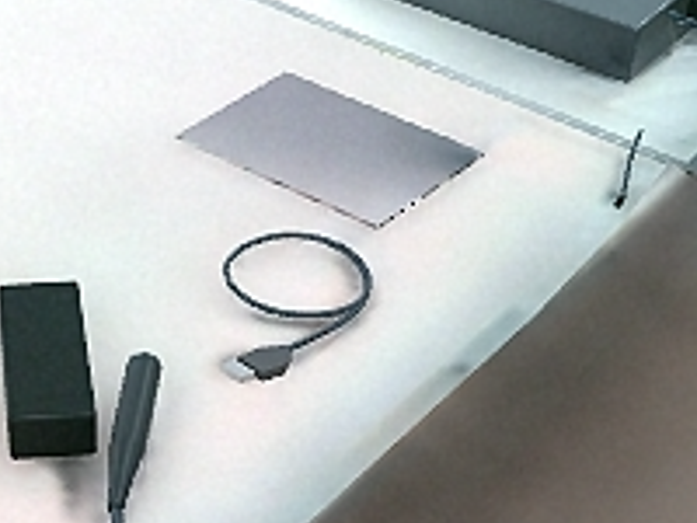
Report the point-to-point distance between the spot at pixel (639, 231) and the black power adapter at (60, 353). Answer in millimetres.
344
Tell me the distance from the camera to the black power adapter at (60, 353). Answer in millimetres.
942
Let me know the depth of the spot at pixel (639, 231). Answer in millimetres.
1083
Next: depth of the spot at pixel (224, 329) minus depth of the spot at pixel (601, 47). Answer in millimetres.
-233
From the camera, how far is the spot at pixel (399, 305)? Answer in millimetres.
1044
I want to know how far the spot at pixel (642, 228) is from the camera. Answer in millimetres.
1086
